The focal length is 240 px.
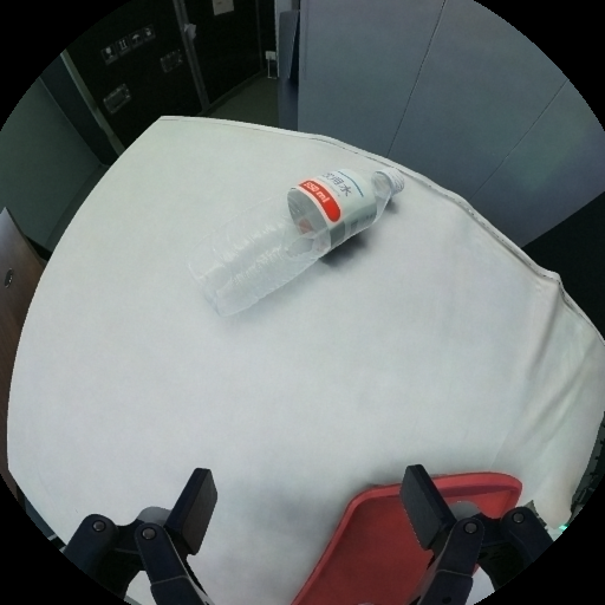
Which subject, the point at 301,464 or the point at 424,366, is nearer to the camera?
the point at 301,464

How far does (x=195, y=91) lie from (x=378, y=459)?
1.983m

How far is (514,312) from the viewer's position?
224 mm

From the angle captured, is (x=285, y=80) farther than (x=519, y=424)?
Yes

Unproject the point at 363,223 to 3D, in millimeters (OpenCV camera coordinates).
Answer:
(54, -69, 199)

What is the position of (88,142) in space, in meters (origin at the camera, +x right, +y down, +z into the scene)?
(-1.433, -1.070, 0.872)

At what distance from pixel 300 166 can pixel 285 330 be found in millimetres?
200

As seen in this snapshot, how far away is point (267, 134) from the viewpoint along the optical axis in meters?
0.279

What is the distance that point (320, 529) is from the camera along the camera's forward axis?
16.1 centimetres

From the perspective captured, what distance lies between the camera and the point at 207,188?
0.251 m

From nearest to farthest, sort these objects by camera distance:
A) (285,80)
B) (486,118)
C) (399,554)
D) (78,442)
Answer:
(399,554) → (78,442) → (486,118) → (285,80)

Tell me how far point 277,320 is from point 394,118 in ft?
2.841

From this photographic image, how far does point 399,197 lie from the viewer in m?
0.255

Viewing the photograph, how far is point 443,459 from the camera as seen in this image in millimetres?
181

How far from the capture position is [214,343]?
0.679ft

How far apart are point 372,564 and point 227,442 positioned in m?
0.224

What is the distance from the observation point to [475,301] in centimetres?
22.5
